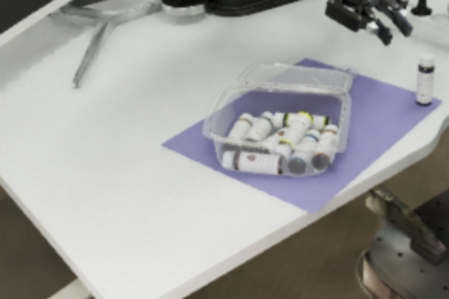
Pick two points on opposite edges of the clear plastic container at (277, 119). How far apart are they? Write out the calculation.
Real size ≈ 18.3 cm
Edges: (206, 116), (349, 122)
Apparent size = √((349 − 206)² + (122 − 116)²) = 143 px
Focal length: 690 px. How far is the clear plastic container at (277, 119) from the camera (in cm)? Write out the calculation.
Depth = focal length × real size / apparent size = 690 × 18.3 / 143 = 88.3 cm
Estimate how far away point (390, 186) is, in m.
2.070
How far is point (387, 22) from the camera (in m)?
1.265
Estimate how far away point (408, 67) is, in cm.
112.8
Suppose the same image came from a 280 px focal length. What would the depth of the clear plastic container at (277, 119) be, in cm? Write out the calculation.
Depth = focal length × real size / apparent size = 280 × 18.3 / 143 = 35.8 cm
